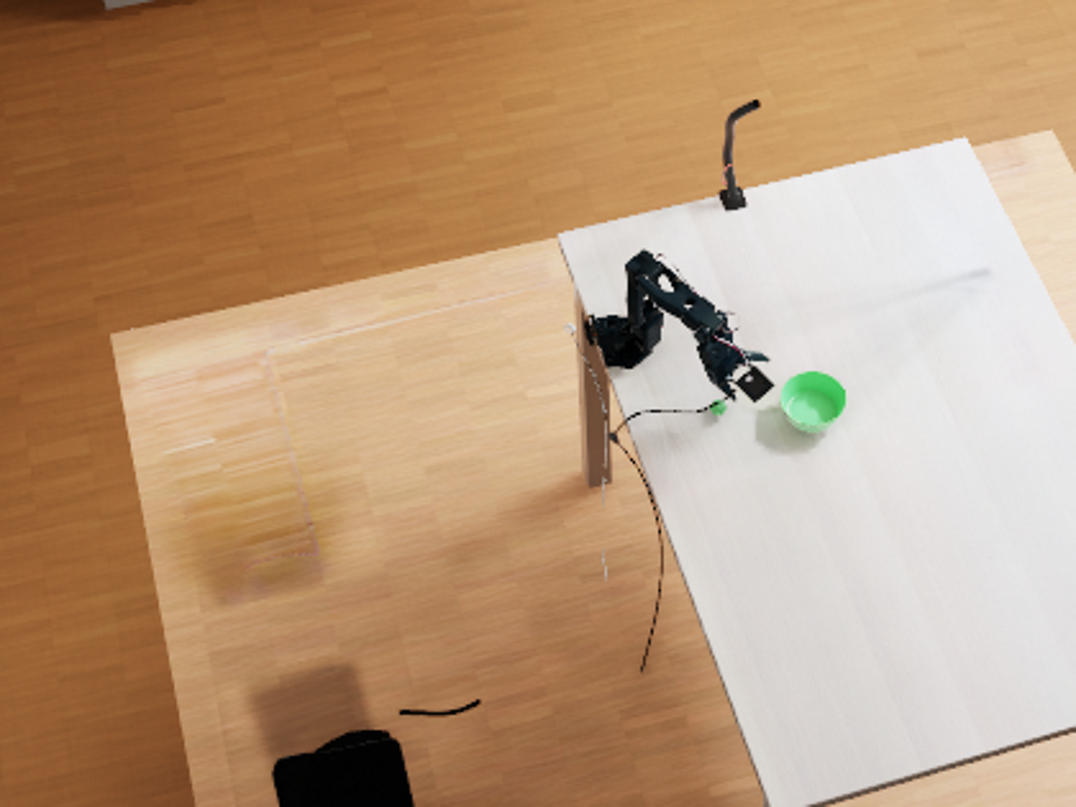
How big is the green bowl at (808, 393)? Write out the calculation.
Real size ~ 11.0 cm
Edges: (789, 376), (834, 422)
Size in pixels = sqrt((834 - 789)**2 + (422 - 376)**2) = 64 px
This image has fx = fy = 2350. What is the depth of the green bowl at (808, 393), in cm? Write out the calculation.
Depth = focal length * real size / size in pixels = 2350 * 11.0 / 64 = 403.9 cm
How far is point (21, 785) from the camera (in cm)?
436.3
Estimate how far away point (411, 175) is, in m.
5.29
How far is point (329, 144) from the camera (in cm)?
534.0
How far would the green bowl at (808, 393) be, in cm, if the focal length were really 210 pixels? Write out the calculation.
Depth = focal length * real size / size in pixels = 210 * 11.0 / 64 = 36.1 cm
